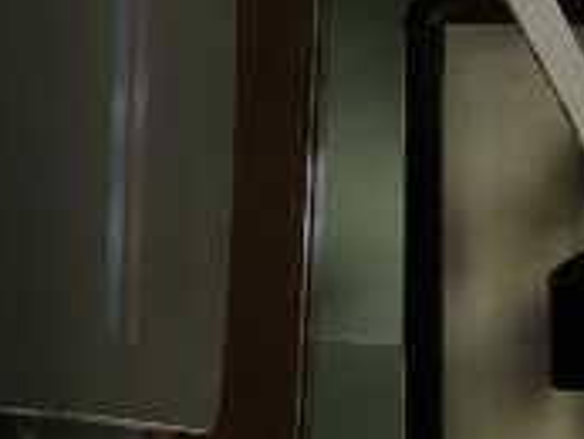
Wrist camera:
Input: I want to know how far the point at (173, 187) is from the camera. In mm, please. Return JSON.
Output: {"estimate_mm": 272}
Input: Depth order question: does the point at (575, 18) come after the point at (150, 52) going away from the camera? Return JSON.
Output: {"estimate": false}
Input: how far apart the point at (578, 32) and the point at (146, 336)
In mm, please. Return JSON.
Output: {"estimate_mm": 164}
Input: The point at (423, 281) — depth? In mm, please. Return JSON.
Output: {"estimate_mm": 89}
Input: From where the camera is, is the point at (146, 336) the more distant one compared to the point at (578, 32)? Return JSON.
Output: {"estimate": true}
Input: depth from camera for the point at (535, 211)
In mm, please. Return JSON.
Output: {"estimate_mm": 93}
